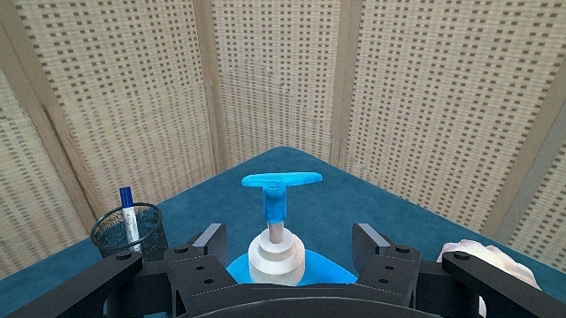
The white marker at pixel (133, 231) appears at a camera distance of 421 mm.
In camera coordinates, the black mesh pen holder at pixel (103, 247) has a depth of 364 mm.
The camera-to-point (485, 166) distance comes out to 807 mm.
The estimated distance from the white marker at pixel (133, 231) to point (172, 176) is 650 mm.
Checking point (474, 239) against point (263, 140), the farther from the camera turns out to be point (263, 140).
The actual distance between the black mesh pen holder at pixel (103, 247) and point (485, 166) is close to 907 mm.
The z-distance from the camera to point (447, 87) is 792 mm.
